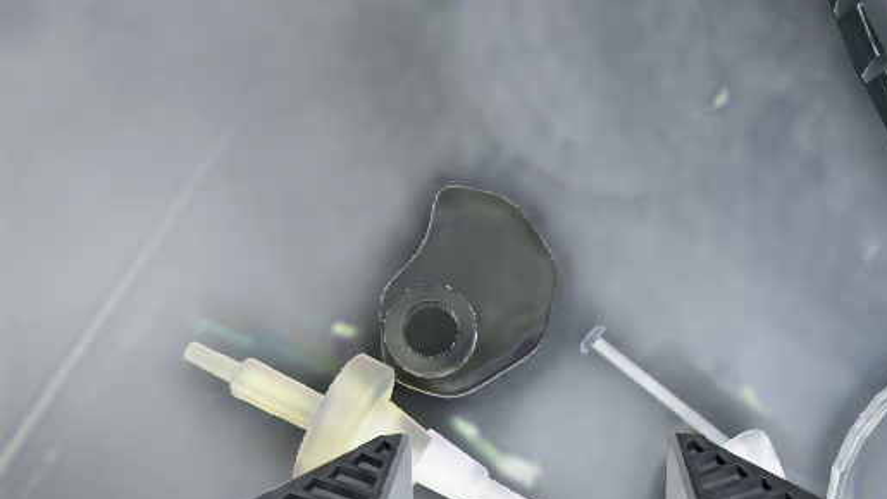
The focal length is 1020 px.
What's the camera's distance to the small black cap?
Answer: 0.210 m.
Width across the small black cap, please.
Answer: 0.032 m.
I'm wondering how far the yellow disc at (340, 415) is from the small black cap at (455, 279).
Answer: 0.040 m.
